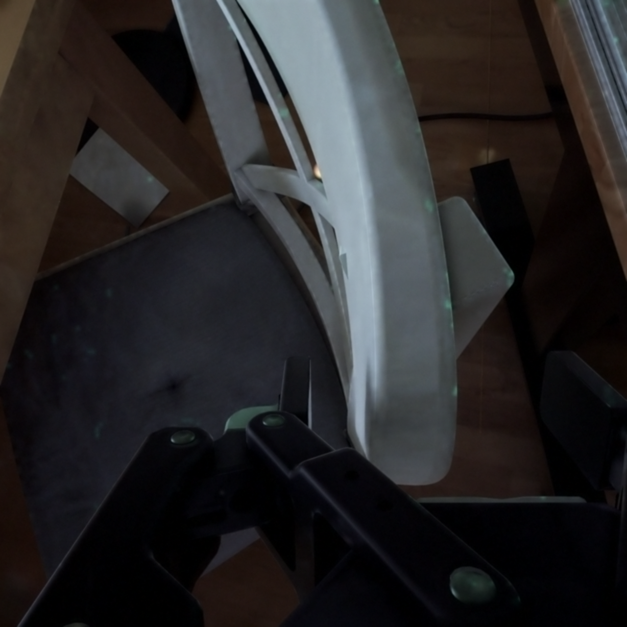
**In this picture, how far from the camera is the point at (449, 471)? No need to be exact.**
0.98 metres

**I'd like the distance from the camera to the point at (331, 154). No need to be exact.**
0.21 metres

**Judging from the image, how far is the point at (311, 5) from the point at (331, 154)? No need to be exact.**
0.05 metres

**Can you tell how far the point at (311, 5) is from the camera? No need to be exact.**
0.19 metres

**Estimate how far from the lens the point at (55, 363) is. No need to be exact.**
0.67 metres

